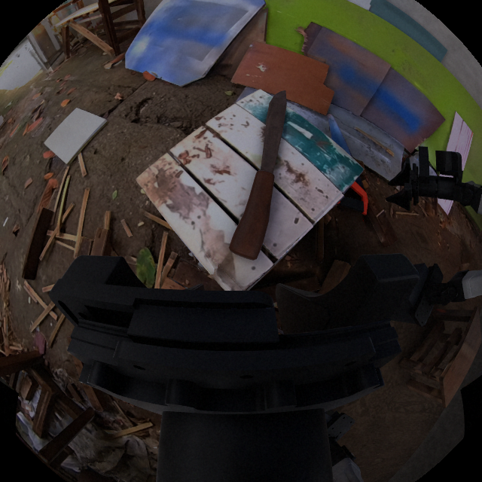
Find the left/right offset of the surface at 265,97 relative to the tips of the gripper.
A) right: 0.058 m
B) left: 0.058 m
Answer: A) right: 0.058 m
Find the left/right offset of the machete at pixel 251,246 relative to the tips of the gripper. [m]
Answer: Right: 0.017 m
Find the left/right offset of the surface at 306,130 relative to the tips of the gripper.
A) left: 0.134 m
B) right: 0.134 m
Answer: B) right: 0.134 m
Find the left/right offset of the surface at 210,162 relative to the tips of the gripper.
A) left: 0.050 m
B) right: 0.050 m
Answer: A) left: 0.050 m
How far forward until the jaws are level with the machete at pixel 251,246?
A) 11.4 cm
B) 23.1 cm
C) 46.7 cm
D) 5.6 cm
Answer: A) 11.4 cm
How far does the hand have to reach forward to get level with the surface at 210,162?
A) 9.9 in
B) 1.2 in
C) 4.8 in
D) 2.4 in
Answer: A) 9.9 in
